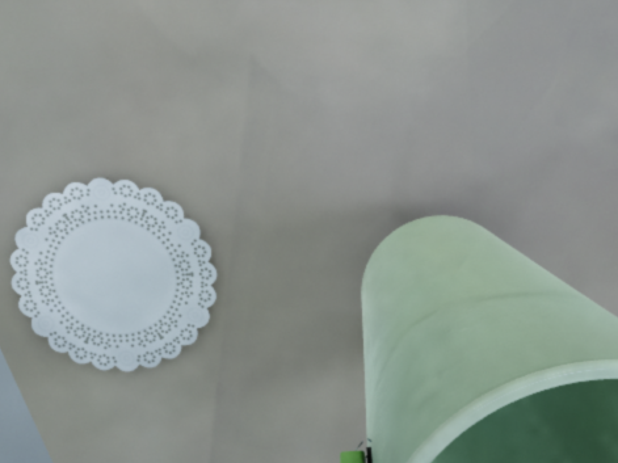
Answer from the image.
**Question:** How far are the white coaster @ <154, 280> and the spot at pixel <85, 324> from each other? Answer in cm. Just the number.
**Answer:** 4

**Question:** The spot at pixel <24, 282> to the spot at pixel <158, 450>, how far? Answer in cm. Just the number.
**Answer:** 11

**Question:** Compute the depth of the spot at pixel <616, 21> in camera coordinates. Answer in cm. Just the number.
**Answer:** 29

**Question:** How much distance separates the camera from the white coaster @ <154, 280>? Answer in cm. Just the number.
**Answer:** 32

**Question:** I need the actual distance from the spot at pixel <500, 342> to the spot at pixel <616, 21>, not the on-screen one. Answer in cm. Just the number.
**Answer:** 22

